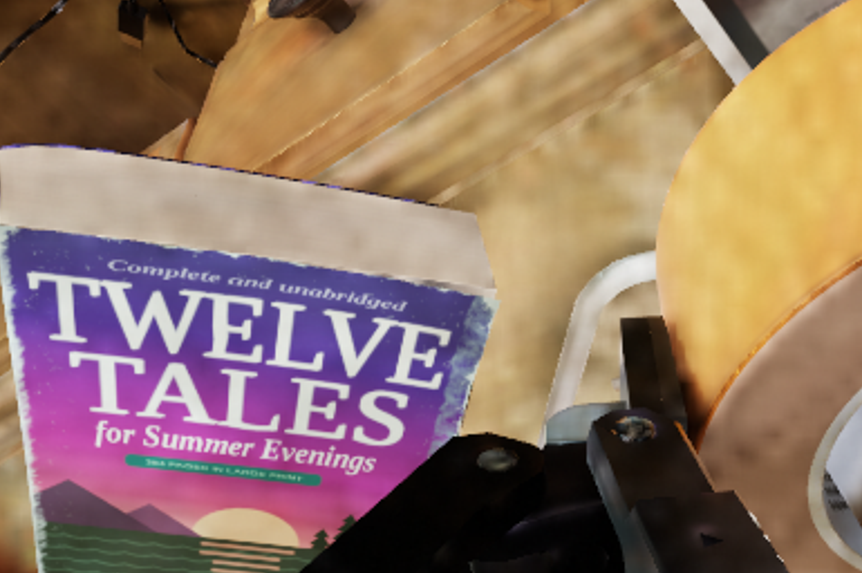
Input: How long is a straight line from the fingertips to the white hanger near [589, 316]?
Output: ~0.089 meters.
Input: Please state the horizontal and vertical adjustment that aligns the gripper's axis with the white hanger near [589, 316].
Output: 0.018 meters to the left, then 0.025 meters down.
